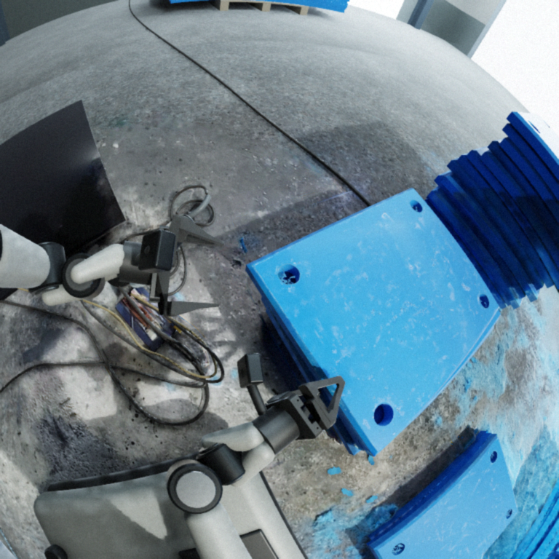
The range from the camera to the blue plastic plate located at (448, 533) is 0.416 m.
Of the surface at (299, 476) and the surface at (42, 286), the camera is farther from the surface at (299, 476).
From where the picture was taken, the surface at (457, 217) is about 0.593 m away.
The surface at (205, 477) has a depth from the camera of 0.244 m.
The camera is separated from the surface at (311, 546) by 0.450 m.
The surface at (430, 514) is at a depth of 0.440 m.
